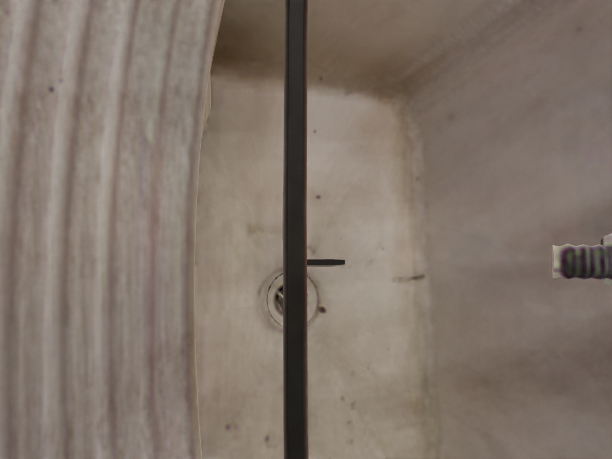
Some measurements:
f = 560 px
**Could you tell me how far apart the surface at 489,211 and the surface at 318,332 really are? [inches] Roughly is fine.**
~8in.

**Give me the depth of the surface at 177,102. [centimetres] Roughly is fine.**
~30cm.

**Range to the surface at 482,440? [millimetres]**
~479mm.

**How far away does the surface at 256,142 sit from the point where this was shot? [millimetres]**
~517mm.

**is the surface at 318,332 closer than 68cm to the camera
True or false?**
True.

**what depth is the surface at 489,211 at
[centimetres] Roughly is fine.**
~47cm.

